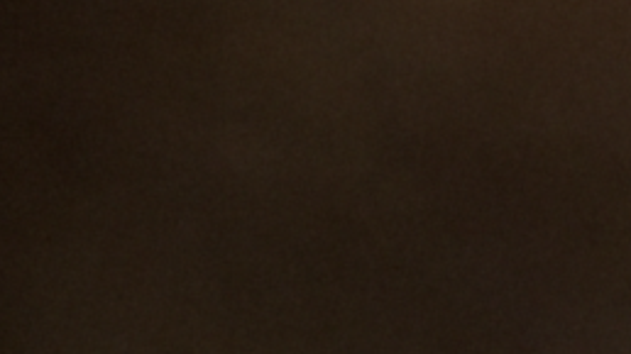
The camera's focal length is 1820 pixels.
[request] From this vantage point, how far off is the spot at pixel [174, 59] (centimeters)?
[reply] 6.2
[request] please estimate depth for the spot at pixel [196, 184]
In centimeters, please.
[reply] 6.4
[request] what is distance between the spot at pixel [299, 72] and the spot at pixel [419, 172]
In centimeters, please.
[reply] 0.5
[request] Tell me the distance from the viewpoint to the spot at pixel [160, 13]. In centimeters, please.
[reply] 6.2
